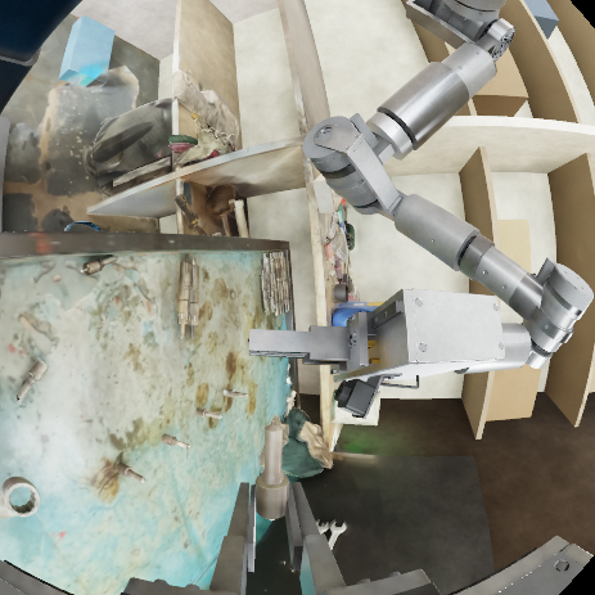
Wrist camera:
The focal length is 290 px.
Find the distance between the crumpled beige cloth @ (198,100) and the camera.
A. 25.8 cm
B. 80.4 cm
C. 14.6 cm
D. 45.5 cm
B. 80.4 cm
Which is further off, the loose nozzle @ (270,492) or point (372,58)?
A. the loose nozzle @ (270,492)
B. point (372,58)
B. point (372,58)
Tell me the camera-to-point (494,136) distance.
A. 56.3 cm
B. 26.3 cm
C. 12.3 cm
A. 56.3 cm
